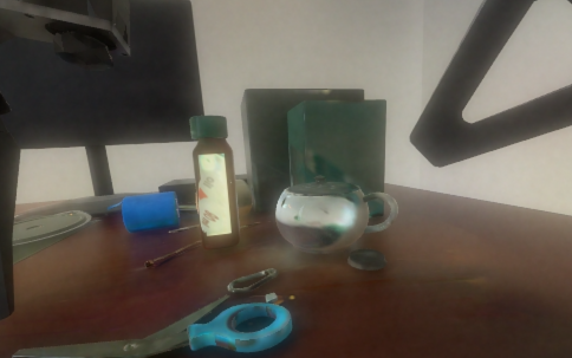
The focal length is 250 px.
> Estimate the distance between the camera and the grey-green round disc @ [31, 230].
approximately 35.9 cm
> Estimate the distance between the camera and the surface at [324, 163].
approximately 30.7 cm
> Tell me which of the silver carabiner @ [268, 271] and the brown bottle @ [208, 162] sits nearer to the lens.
the silver carabiner
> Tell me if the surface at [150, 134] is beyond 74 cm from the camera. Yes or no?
no
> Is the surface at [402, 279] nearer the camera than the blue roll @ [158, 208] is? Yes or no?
yes
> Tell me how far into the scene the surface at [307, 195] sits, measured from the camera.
approximately 21.7 cm
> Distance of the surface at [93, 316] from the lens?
approximately 15.9 cm
